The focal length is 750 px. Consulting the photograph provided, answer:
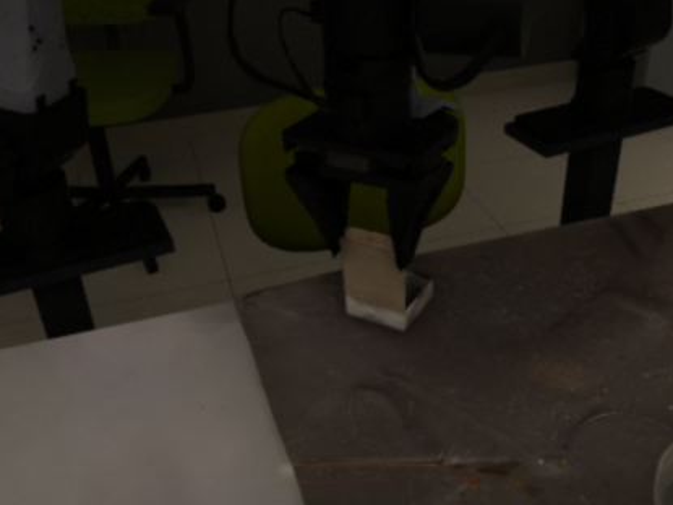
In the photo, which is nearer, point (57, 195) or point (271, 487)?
point (271, 487)

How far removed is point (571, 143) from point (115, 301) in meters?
1.453

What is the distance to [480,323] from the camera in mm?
579

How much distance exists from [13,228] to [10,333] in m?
1.383

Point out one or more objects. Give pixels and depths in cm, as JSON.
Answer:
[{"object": "open cardboard box", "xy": [383, 281], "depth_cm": 55.7}]

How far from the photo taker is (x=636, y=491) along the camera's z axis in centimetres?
43.9

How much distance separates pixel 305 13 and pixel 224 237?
1786mm

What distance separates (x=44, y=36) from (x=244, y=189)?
565 mm

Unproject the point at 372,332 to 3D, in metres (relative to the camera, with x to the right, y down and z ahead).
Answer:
(0.028, 0.062, 0.577)

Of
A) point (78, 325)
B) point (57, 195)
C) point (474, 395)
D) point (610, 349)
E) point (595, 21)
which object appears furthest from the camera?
point (595, 21)

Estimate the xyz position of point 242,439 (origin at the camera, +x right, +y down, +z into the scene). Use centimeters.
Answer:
(-6.2, 12.3, 49.2)

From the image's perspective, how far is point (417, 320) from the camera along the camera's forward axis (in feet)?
1.923

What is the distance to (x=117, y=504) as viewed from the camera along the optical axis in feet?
1.485

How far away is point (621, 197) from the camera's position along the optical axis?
2325mm

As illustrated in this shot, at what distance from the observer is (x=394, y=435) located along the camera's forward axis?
48.5 cm

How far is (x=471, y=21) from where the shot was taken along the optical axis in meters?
0.414

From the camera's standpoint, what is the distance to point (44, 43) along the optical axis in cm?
54.6

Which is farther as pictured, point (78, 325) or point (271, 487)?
point (78, 325)
